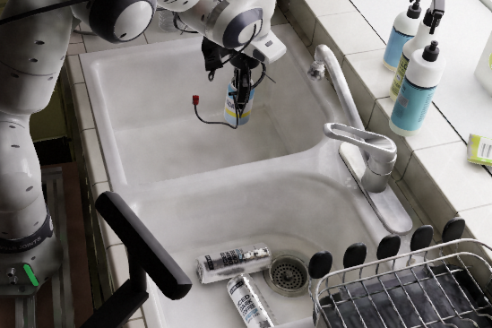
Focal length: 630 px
0.1 meters wide hole, the soap bottle located at x=427, y=79 pass or not yes
